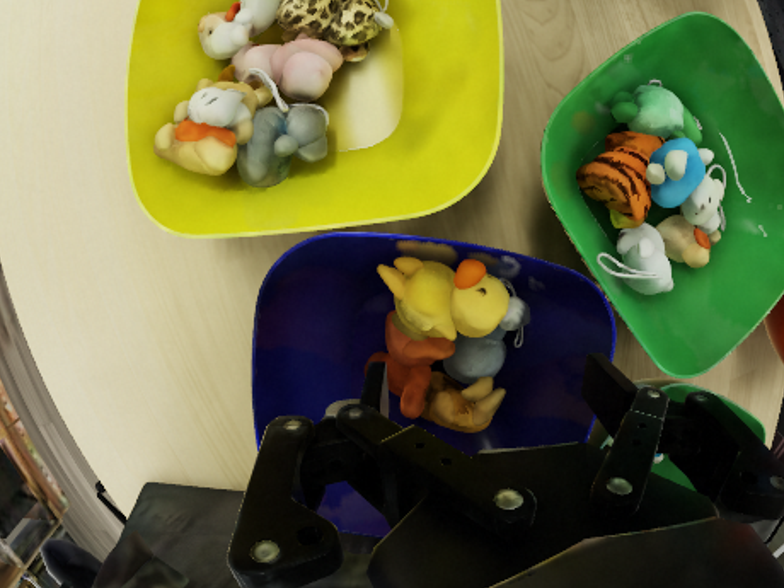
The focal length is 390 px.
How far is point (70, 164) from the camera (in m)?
0.208
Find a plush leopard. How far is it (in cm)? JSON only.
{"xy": [334, 19], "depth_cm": 17.3}
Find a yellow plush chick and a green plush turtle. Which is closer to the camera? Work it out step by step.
Yellow plush chick: pixel (425, 290), depth: about 21.1 cm
Green plush turtle: pixel (668, 120), depth: about 19.1 cm
Depths: 19.1 < 21.1
Closer to the camera: green plush turtle
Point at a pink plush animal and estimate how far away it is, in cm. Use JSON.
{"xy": [294, 60], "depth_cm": 17.3}
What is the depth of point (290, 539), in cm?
6.8
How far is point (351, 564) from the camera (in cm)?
7.2
